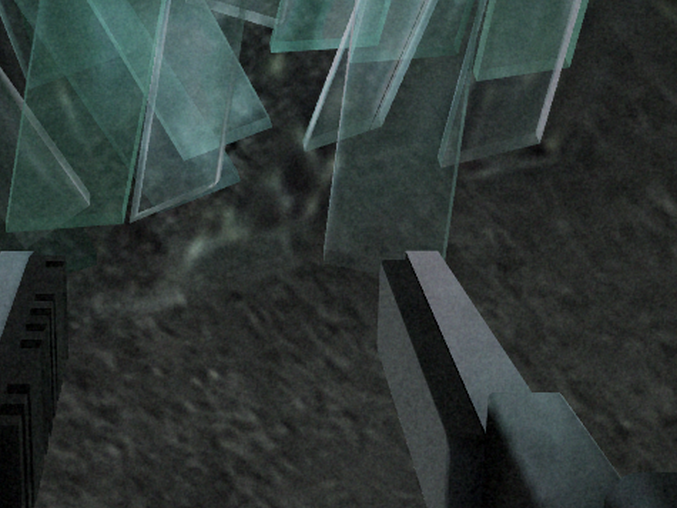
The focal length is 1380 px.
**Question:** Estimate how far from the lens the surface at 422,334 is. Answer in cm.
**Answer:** Around 13.5 cm

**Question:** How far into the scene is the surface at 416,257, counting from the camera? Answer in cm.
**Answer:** Around 15.5 cm

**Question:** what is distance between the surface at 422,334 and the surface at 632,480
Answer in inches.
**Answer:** Around 2.2 in

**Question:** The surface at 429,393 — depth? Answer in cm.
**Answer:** Around 12.3 cm

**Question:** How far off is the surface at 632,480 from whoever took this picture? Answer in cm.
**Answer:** Around 8.1 cm

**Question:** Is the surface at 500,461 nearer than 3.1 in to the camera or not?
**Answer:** Nope

